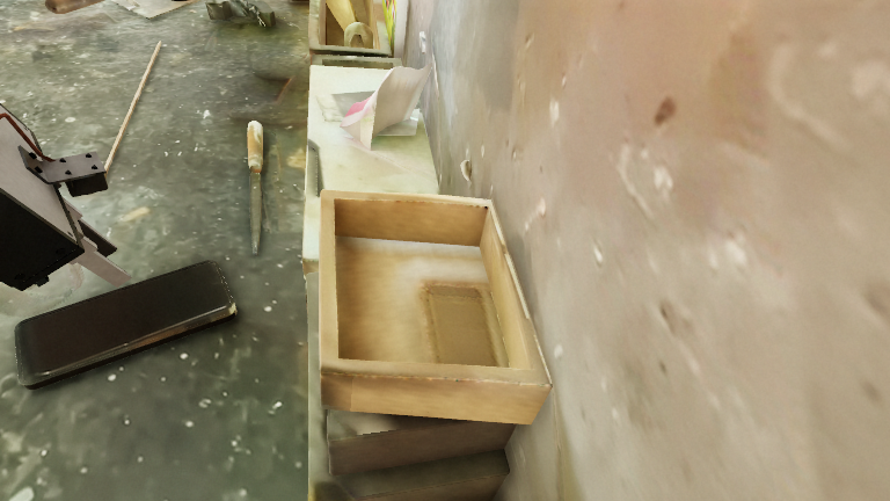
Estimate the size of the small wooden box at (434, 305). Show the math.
Physical size ≈ 12.8 cm
Opposite edges: (430, 417), (440, 194)
Apparent size = √((440 − 430)² + (417 − 194)²) = 223 px
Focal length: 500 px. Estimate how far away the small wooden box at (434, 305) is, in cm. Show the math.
Depth = focal length × physical size / apparent size = 500 × 12.8 / 223 = 28.7 cm
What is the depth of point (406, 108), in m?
0.512
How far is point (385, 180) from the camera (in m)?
0.462
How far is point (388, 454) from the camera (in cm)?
26.3
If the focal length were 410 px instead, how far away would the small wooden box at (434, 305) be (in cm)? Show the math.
Depth = focal length × physical size / apparent size = 410 × 12.8 / 223 = 23.5 cm
